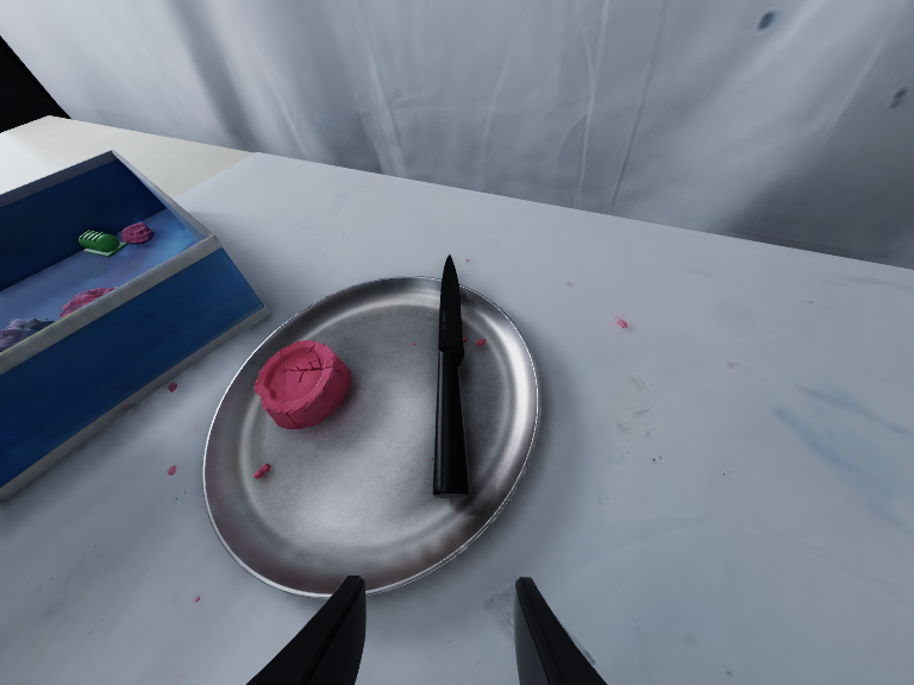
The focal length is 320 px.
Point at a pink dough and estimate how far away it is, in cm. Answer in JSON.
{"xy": [271, 375], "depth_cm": 26.4}
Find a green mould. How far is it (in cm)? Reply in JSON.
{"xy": [99, 243], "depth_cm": 45.3}
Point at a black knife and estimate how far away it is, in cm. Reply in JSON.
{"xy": [454, 482], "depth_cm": 20.0}
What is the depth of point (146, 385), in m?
0.296
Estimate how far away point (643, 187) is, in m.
0.404
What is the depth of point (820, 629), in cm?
15.8
